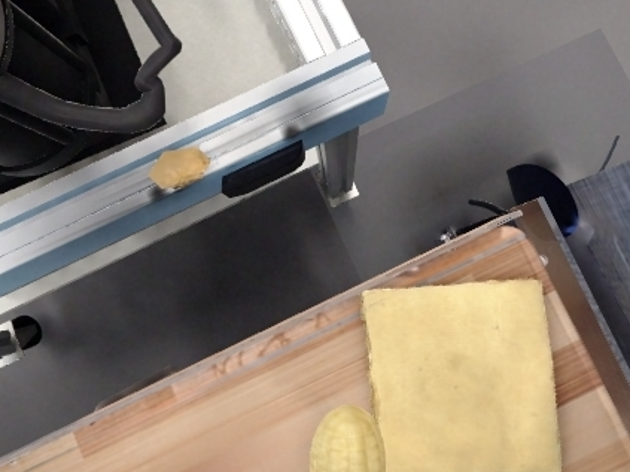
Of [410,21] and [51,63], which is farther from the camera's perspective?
[410,21]

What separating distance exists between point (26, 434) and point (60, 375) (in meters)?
0.117

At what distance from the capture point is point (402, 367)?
0.238 meters

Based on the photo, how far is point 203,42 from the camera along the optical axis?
313 mm

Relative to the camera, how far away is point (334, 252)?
781mm

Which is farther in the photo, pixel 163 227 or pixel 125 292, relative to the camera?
pixel 125 292

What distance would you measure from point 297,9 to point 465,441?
284mm

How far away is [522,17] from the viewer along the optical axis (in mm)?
795

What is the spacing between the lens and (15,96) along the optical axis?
0.191 m

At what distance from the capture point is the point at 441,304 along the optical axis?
23.8cm

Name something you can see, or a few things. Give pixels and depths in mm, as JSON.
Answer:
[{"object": "yellow corn cob", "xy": [361, 444], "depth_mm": 162}, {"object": "yellow cloth", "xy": [457, 413], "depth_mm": 233}]

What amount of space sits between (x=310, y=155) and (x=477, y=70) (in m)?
0.434

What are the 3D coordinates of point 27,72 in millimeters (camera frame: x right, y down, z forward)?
(-135, -78, 205)

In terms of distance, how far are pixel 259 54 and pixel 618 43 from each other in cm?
83.8

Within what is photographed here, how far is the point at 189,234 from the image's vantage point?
80.4 centimetres

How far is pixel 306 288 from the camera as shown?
779 mm

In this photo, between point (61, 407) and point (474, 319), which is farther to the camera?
point (61, 407)

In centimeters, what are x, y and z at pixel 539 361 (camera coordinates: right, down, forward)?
(13.2, 7.3, 23.1)
